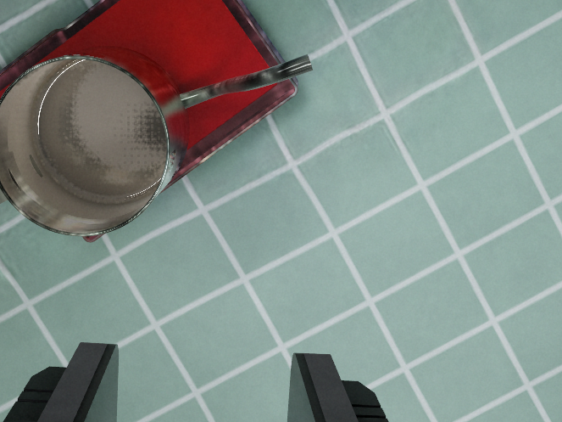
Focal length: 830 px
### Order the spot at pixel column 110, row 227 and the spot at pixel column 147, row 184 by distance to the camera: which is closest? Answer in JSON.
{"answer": "spot at pixel column 110, row 227"}

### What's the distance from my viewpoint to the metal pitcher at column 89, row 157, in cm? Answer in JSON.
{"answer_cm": 36.9}

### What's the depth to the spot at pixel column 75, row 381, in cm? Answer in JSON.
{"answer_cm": 13.3}

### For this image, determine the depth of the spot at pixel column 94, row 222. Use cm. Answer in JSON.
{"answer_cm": 32.3}

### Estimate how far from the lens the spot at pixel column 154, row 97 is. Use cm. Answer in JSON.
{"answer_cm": 29.0}

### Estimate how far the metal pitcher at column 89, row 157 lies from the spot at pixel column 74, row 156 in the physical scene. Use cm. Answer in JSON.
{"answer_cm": 0.7}

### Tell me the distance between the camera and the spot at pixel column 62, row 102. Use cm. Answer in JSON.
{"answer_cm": 36.3}

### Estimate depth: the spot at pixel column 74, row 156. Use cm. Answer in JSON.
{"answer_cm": 36.8}

